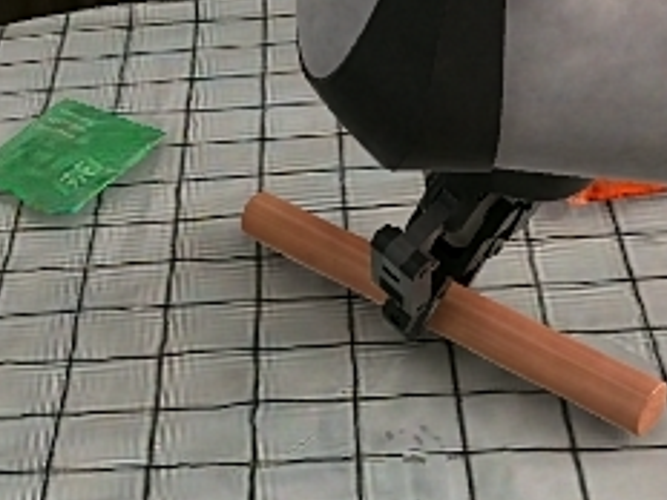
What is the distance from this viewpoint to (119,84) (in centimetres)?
83.6

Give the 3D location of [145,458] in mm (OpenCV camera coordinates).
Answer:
(-86, 96, 567)

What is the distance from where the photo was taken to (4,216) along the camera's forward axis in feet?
2.379

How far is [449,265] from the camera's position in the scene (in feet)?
1.854

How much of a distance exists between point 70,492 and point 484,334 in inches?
8.03

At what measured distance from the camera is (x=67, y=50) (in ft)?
2.870

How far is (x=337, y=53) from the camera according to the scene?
326 mm

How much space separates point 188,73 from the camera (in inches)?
33.13

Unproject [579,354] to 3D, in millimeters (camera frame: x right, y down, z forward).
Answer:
(108, 47, 570)

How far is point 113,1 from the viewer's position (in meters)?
0.968

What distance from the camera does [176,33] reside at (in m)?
0.885

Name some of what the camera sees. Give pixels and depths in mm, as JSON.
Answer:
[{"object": "green packet", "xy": [35, 159], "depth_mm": 745}, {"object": "wooden stick", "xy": [622, 383], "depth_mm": 556}]
